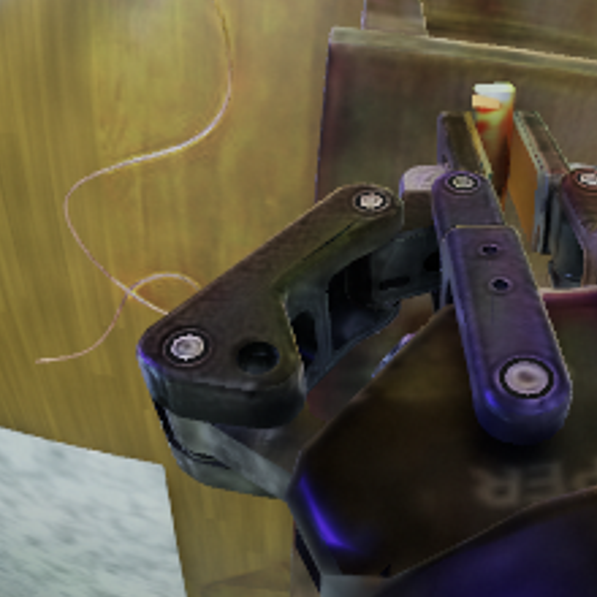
Q1. Quick one: the spot at pixel (x=128, y=267) or the spot at pixel (x=118, y=23), which is farther out from the camera?
A1. The spot at pixel (x=128, y=267)

Q2. Check which of the spot at pixel (x=234, y=237) and the spot at pixel (x=237, y=36) is farther from the camera.
A2. The spot at pixel (x=234, y=237)

Q3. How far into the scene is the spot at pixel (x=44, y=123), counting from the camera?
A3. 1053 mm

Q4. From this vantage point, how far off is the spot at pixel (x=210, y=183)?
A4. 1097 mm

Q5. The spot at pixel (x=476, y=17) closer than 900 mm to the lens?
A5. Yes

Q6. Please compute the straight-line distance between the spot at pixel (x=234, y=237) and the spot at pixel (x=476, y=17).
A6. 756 mm

Q7. Quick check: how far is the spot at pixel (x=128, y=267) from the spot at pixel (x=237, y=36)?
A7. 523 mm

Q8. If I drew a straight line from the spot at pixel (x=118, y=23) to the spot at pixel (x=44, y=123), how long would it be?
A8. 243 mm

